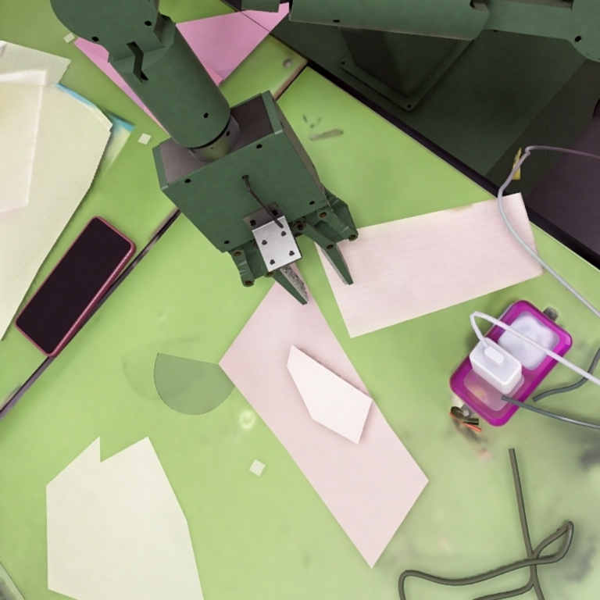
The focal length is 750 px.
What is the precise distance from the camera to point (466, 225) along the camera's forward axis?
27.67 inches

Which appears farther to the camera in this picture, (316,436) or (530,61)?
(530,61)

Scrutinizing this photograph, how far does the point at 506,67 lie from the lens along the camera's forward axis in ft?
4.258

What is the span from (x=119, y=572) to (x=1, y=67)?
645 mm

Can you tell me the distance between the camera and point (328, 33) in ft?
4.705

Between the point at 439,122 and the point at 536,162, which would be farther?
the point at 536,162

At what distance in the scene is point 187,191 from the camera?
51.1cm

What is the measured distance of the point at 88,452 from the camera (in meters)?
0.767

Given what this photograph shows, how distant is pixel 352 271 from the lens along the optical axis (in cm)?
72.6

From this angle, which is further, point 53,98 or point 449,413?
point 53,98

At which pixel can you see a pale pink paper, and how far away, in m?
(355,444), 0.681 m

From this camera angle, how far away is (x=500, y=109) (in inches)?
50.41

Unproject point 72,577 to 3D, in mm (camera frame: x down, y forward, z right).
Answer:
(272, 734, -223)

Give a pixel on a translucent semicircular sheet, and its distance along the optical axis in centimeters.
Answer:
(180, 391), 75.2 centimeters

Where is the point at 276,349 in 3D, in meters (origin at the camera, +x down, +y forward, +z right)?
(0.048, 0.729, -0.022)

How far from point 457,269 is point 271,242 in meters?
0.216

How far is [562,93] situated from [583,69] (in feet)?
0.188

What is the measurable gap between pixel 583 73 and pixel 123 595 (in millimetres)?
1101

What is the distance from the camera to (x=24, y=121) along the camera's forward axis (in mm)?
917

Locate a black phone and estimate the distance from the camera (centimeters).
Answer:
(49, 334), 81.8 centimeters

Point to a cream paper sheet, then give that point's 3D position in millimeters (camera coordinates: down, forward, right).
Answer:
(135, 532), at (225, 726, -159)

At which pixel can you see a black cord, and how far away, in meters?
(532, 561), 0.602 meters
